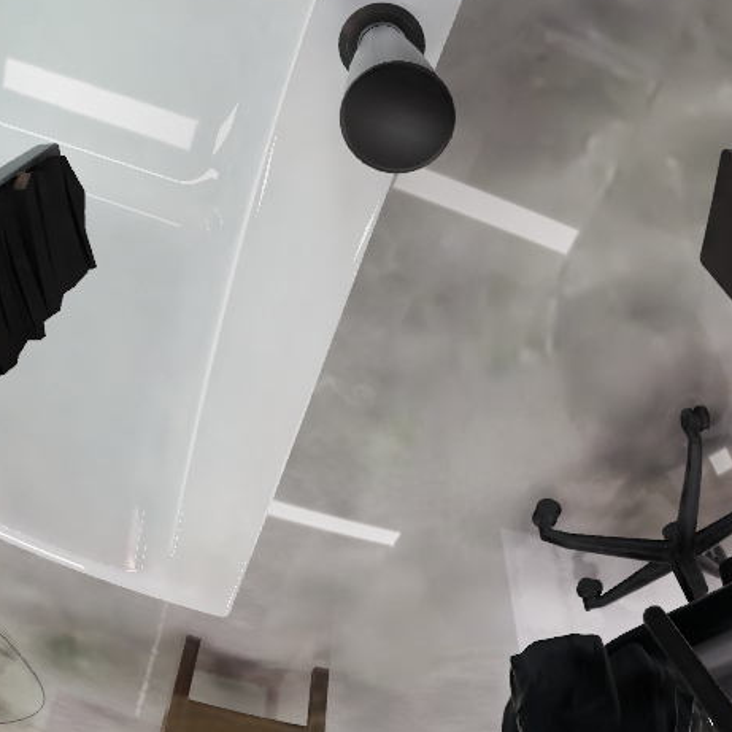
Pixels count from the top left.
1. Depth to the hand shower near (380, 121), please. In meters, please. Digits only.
0.139
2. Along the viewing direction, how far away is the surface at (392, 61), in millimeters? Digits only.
132
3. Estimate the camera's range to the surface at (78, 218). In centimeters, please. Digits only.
8.5
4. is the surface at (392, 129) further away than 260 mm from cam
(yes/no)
no
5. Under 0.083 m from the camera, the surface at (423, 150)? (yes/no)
no
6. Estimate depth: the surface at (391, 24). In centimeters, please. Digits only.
27.7
